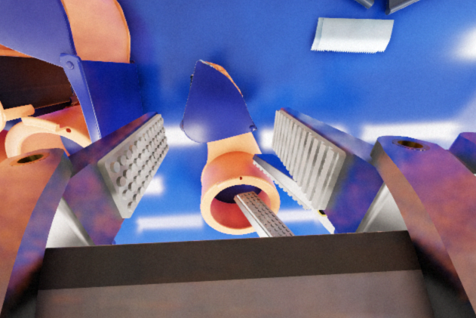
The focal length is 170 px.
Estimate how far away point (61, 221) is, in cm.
3.7
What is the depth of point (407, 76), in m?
0.149
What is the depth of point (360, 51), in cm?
13.7
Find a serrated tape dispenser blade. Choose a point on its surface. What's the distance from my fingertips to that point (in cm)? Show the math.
Where the fingertips would meet: at (219, 127), depth ≈ 10.0 cm
Serrated tape dispenser blade: at (369, 36), depth ≈ 12.8 cm
Forward = object depth - fingertip depth = 12.8 - 10.0 = 2.8 cm
Right of the fingertips ≈ 11.4 cm
Down from the fingertips ≈ -7.7 cm
Total distance = sqrt(forward^2 + right^2 + down^2) = sqrt(2.8^2 + 11.4^2 + (-7.7)^2) = 14.0 cm
